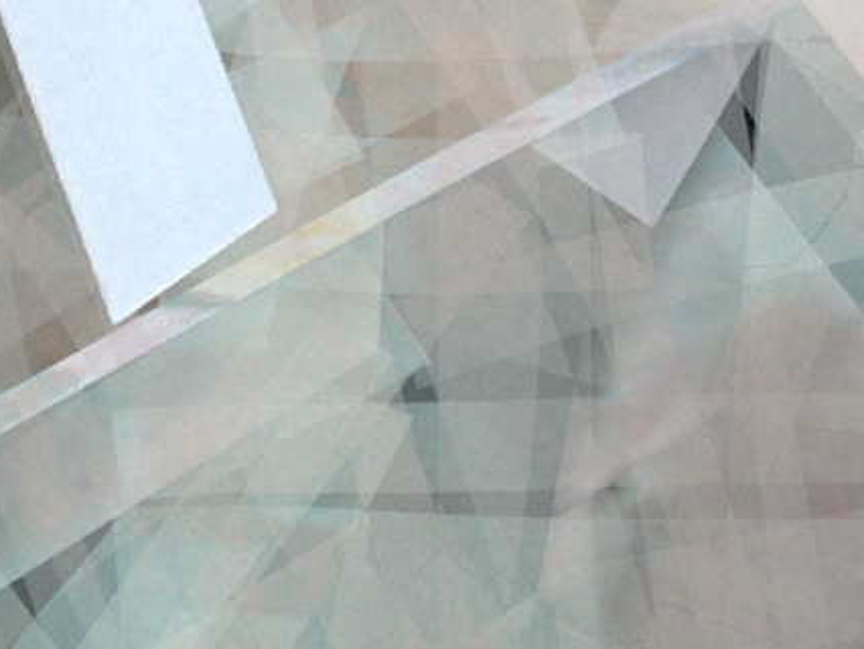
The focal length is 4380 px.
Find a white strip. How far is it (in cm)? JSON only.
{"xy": [134, 155], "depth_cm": 72.0}
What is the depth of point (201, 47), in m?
0.727
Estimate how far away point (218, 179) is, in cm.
71.8
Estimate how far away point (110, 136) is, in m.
0.721
